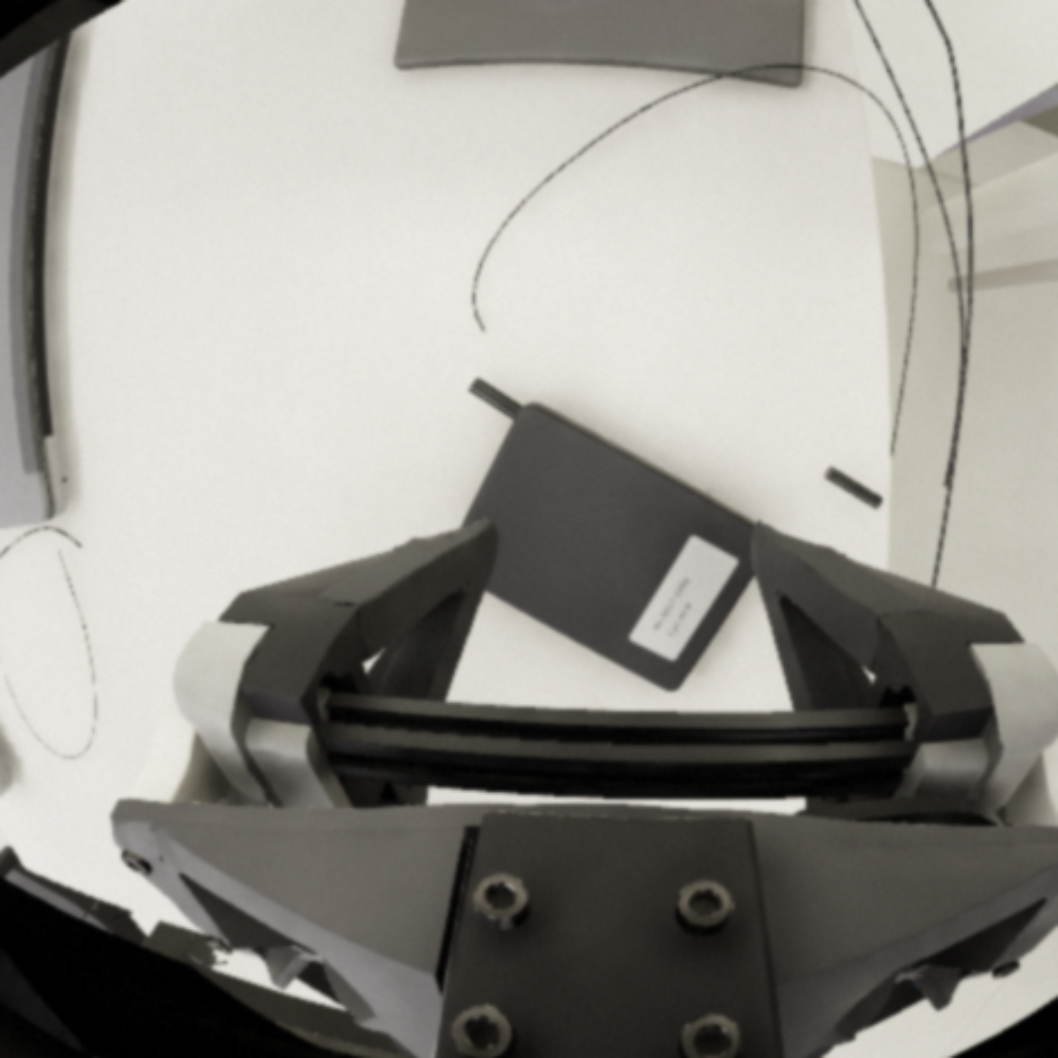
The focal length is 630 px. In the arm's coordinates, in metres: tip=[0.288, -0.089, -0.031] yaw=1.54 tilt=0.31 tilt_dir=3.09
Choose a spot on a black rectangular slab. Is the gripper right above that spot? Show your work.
Black rectangular slab: at (615, 518)
Spot straight below the gripper: (625, 496)
Gap right in the picture ≈ -0.004 m
Gap up in the picture ≈ -0.007 m
Picture right, in the arm's axes = (cos(yaw), sin(yaw)) = (cos(1.54), sin(1.54)) = (0.031, 1.000)
Picture up, in the arm's axes = (-sin(yaw), cos(yaw)) = (-1.000, 0.031)
Move = gap right × picture right + gap up × picture up = -0.004 × (0.031, 1.000) + (-0.007) × (-1.000, 0.031) = (0.007, -0.004) m
Goal = tip + move = (0.288, -0.089) + (0.007, -0.004) = (0.295, -0.093) m
Length of the move = √(0.007² + (-0.004)²) = 0.008 m
Lined up (within 0.02 m)? 0.008 < 0.02, so yes
